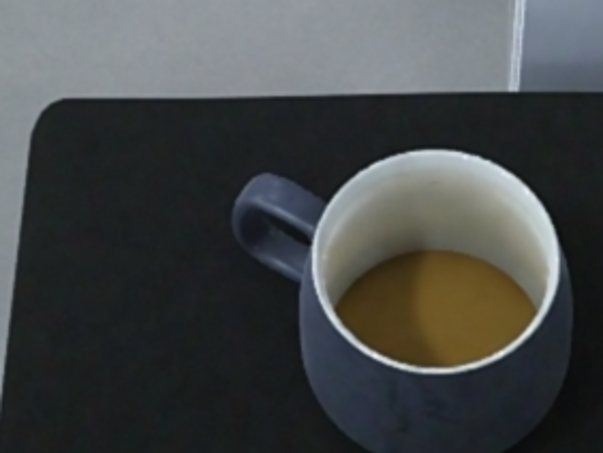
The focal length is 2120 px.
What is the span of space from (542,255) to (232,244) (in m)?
0.123

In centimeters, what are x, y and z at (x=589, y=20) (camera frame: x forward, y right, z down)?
(82.0, 11.1, -8.0)

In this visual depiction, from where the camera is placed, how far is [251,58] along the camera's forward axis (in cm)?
167.7

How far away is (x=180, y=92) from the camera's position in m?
1.667

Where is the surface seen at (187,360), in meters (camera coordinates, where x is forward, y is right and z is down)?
(0.757, -0.041, 0.048)

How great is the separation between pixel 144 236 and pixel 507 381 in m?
0.170

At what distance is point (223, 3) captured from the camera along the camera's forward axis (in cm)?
170.0

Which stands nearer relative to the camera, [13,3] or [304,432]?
[304,432]

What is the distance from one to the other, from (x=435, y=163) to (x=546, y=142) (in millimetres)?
106

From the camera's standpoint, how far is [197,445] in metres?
0.743

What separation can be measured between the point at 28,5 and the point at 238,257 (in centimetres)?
97.6

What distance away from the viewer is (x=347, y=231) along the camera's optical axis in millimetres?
721

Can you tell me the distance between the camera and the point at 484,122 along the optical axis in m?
0.792

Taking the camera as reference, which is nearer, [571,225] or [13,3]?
[571,225]

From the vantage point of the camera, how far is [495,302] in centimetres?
74.9

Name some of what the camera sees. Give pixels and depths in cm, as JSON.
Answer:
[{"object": "blue-gray cup", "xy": [475, 334], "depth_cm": 74.4}]

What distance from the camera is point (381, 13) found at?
1688 mm
